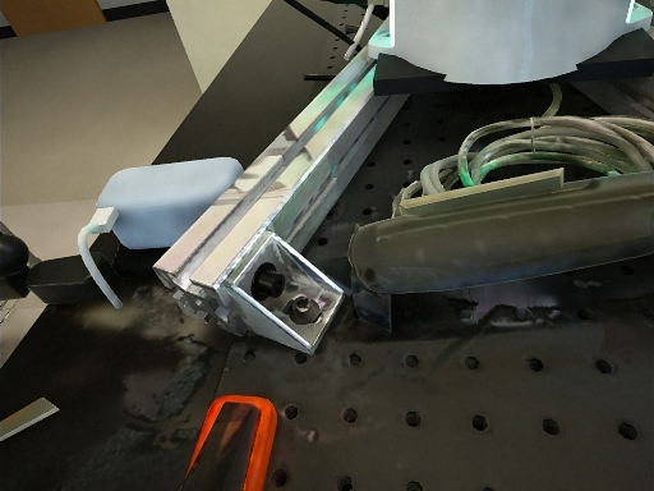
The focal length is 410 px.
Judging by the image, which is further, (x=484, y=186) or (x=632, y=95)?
(x=632, y=95)

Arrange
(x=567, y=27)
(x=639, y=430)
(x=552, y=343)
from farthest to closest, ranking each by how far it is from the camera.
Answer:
1. (x=567, y=27)
2. (x=552, y=343)
3. (x=639, y=430)

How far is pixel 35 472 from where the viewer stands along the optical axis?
18.7 cm

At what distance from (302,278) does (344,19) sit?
17.10 inches

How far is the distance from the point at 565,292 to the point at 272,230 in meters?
0.143

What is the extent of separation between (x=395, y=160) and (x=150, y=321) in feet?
0.625

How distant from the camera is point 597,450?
146 millimetres

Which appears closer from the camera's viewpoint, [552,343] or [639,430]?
[639,430]

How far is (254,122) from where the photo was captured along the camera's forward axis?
392 millimetres

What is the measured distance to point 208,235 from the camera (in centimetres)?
20.2

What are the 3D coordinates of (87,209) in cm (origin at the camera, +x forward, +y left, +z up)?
(165.9, 96.7, 14.7)

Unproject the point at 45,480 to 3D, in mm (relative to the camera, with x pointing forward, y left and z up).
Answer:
(184, 126, -105)

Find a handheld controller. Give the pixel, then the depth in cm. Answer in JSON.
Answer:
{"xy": [593, 215], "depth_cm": 16.0}

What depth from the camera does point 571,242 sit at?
158mm

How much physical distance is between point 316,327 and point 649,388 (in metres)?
0.135

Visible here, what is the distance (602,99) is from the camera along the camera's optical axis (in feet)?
0.949

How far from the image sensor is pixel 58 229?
1592 millimetres

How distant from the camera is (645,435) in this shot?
147 mm
